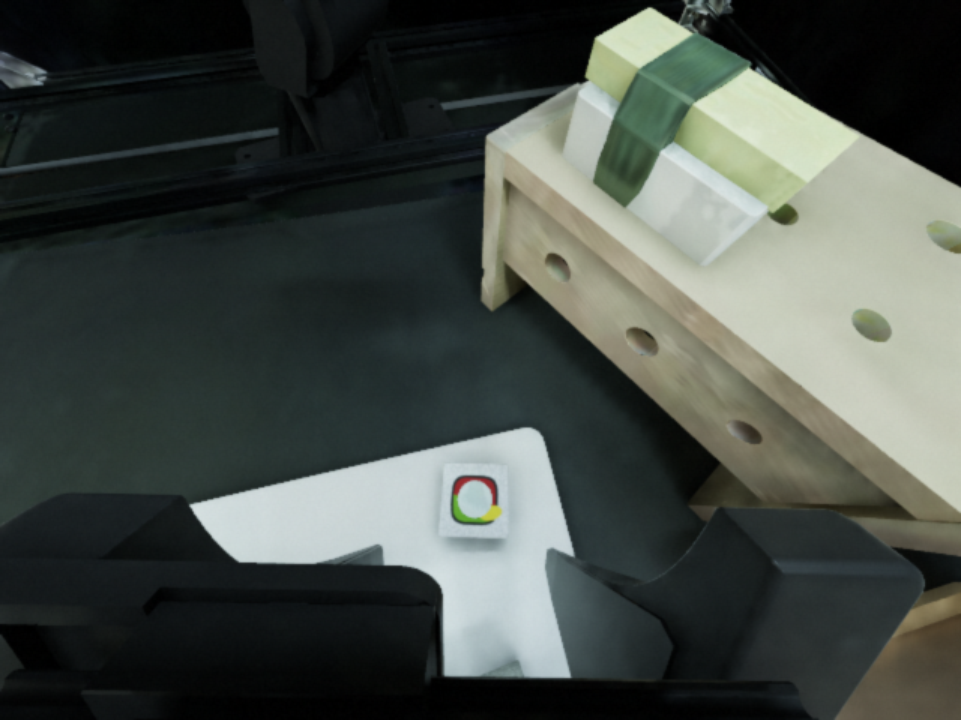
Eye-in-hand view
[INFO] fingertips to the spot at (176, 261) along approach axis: 169 mm
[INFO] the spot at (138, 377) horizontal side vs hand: left
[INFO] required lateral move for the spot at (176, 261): left
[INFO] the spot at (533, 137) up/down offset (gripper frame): up by 170 mm
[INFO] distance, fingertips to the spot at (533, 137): 181 mm
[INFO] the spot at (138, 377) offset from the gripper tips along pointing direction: 104 mm
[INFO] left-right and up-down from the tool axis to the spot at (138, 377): left by 230 mm, then up by 40 mm
